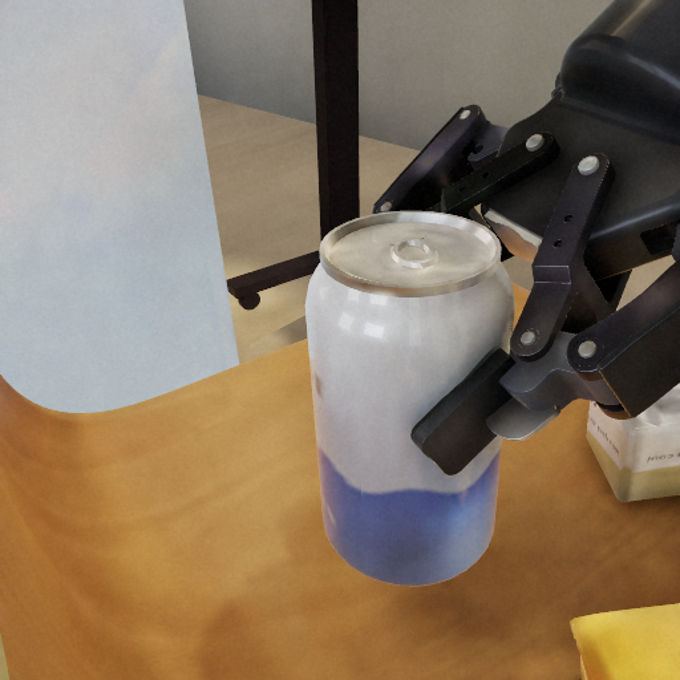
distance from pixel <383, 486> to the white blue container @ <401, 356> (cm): 5.0
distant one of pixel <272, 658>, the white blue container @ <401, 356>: pixel <272, 658>
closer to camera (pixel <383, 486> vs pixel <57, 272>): pixel <383, 486>
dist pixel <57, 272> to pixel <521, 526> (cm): 53.2
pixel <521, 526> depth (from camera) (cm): 32.4
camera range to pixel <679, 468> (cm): 31.1
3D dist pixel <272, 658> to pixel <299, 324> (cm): 137.0
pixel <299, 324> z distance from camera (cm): 163.1
